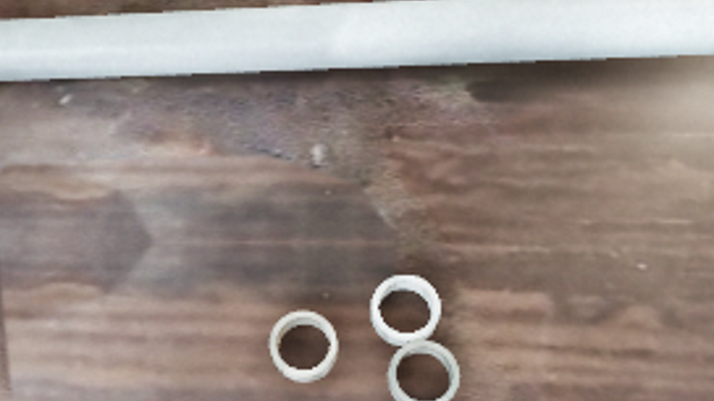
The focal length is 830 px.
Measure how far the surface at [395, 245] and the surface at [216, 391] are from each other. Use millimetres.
about 77 millimeters
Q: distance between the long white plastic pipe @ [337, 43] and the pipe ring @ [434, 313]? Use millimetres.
about 97 millimeters
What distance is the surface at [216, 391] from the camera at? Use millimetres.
about 265 millimeters
